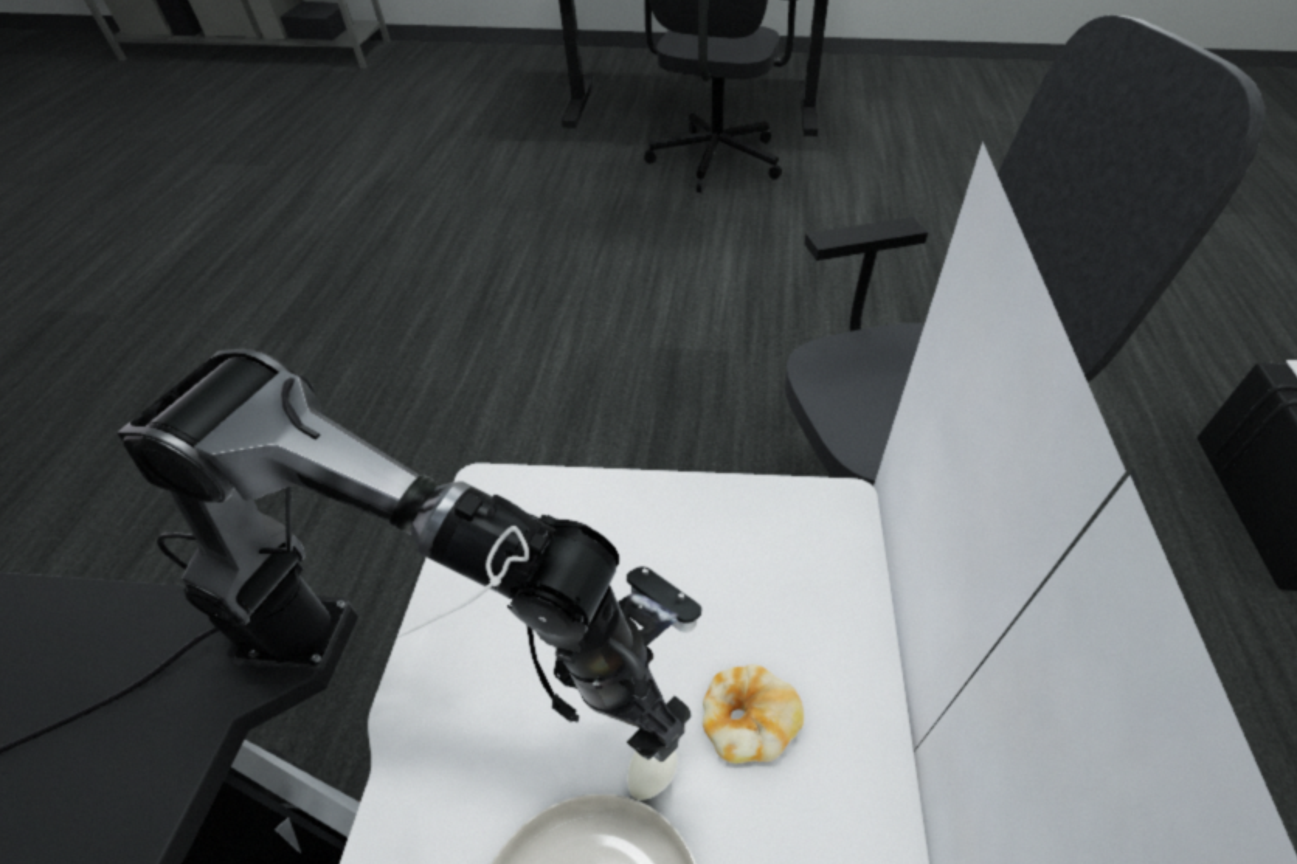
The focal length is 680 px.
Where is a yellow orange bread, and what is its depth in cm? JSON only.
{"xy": [762, 732], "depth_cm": 70.6}
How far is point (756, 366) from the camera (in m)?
2.29
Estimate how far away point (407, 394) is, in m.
2.19
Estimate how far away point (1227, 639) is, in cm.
166.9
